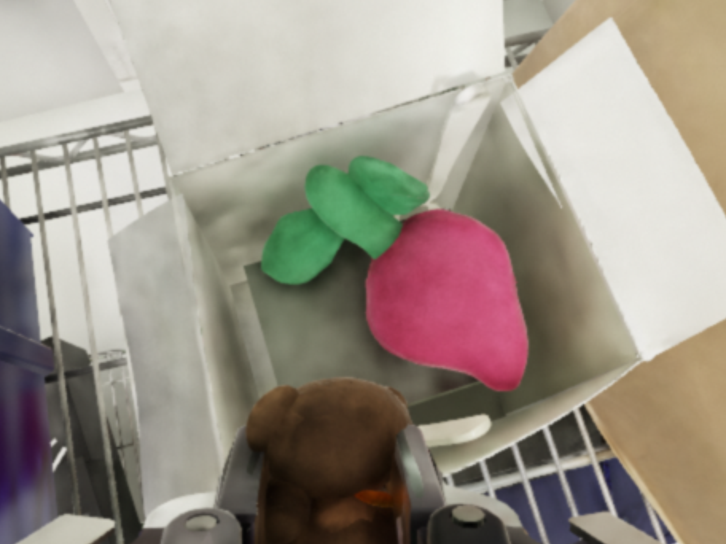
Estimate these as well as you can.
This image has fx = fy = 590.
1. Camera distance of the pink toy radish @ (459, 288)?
21.9 centimetres
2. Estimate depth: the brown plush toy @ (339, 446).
11.8 centimetres
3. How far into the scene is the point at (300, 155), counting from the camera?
23.6 centimetres
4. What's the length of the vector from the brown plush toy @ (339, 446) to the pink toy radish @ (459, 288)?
11.2 centimetres
